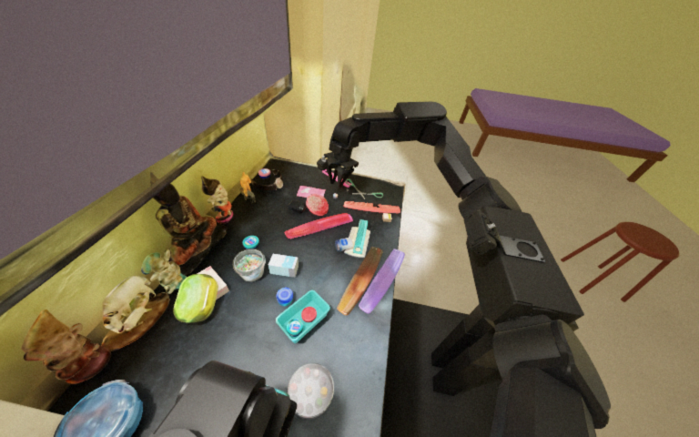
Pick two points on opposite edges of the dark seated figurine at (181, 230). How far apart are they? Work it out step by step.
Real size: about 16.7 cm
Opposite edges: (157, 209), (207, 253)
Size in pixels = sqrt((207 - 157)^2 + (253 - 209)^2) = 67 px
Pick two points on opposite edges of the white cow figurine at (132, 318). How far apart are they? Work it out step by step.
Real size: about 10.9 cm
Opposite edges: (108, 294), (146, 332)
Size in pixels = sqrt((146 - 108)^2 + (332 - 294)^2) = 54 px
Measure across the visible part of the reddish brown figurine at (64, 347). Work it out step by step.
Real size: about 14.4 cm
Opposite edges: (30, 328), (101, 369)
Size in pixels = sqrt((101 - 30)^2 + (369 - 328)^2) = 82 px
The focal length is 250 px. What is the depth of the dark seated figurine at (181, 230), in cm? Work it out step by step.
Distance = focal length * real size / size in pixels = 250 * 16.7 / 67 = 62.3 cm
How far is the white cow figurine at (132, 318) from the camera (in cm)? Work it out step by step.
Distance = focal length * real size / size in pixels = 250 * 10.9 / 54 = 50.5 cm
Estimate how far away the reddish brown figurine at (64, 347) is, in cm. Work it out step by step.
Distance = focal length * real size / size in pixels = 250 * 14.4 / 82 = 43.9 cm
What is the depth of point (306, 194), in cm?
90.4
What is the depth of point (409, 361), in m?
1.06
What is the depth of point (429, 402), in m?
0.96
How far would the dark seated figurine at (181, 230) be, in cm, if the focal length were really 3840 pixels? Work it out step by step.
Distance = focal length * real size / size in pixels = 3840 * 16.7 / 67 = 957.1 cm
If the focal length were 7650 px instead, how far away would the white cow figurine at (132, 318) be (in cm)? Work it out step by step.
Distance = focal length * real size / size in pixels = 7650 * 10.9 / 54 = 1544.2 cm
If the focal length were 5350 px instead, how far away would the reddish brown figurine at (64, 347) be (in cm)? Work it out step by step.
Distance = focal length * real size / size in pixels = 5350 * 14.4 / 82 = 939.5 cm
